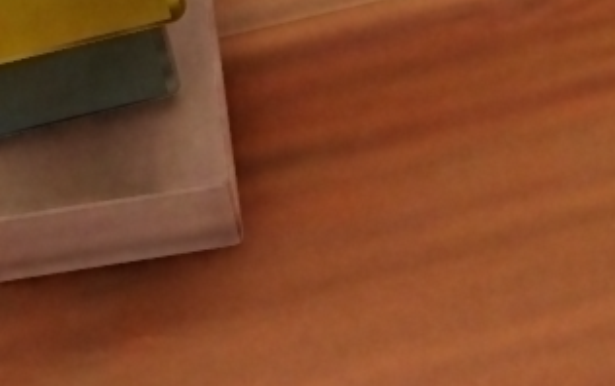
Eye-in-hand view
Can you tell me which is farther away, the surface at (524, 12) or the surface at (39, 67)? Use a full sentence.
Ranking the surface at (524, 12) and the surface at (39, 67) by depth, the farther comes out as the surface at (524, 12).
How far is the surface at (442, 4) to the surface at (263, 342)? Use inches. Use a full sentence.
The actual distance between the surface at (442, 4) and the surface at (263, 342) is close to 1.6 inches.
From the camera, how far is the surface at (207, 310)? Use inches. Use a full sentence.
The surface at (207, 310) appears at a camera distance of 5.2 inches.
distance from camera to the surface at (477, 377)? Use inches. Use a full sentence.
The picture puts the surface at (477, 377) at a depth of 5.0 inches.
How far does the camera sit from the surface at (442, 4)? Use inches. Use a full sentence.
The surface at (442, 4) lies at roughly 5.8 inches from the camera.
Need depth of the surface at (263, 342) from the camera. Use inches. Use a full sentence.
In this image, the depth of the surface at (263, 342) is roughly 5.2 inches.
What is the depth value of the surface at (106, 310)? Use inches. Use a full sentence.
The distance between the camera and the surface at (106, 310) comes out to 5.3 inches.
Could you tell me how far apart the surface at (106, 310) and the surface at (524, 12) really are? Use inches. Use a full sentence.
The estimated distance from the surface at (524, 12) to the surface at (106, 310) is 2.0 inches.
